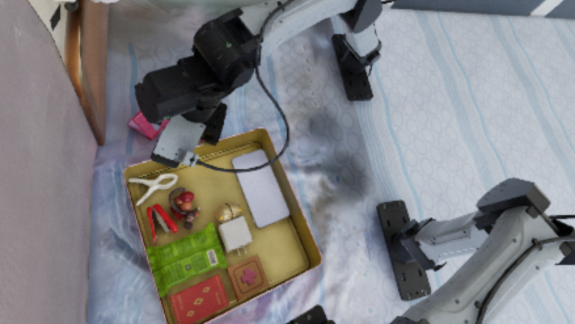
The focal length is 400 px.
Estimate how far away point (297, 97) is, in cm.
95.4
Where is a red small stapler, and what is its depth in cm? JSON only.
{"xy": [160, 211], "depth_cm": 71.2}
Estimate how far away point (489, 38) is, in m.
1.312
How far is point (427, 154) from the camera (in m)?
1.011
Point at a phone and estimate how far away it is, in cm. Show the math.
Location: (257, 197)
Opposite edges: (246, 202), (280, 188)
Size in pixels = √((280 − 246)² + (202 − 188)²) = 37 px
Actual size ≈ 7.4 cm
Depth = focal length × actual size ÷ size in pixels = 400 × 7.4 ÷ 37 = 80.0 cm
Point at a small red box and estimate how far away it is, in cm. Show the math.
Location: (189, 310)
Opposite edges: (191, 286), (205, 316)
Size in pixels = √((205 − 191)² + (316 − 286)²) = 33 px
Actual size ≈ 5.4 cm
Depth = focal length × actual size ÷ size in pixels = 400 × 5.4 ÷ 33 = 65.5 cm
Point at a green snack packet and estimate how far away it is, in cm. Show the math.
Location: (166, 265)
Opposite edges: (178, 238), (193, 277)
Size in pixels = √((193 − 178)² + (277 − 238)²) = 42 px
Actual size ≈ 7.1 cm
Depth = focal length × actual size ÷ size in pixels = 400 × 7.1 ÷ 42 = 67.6 cm
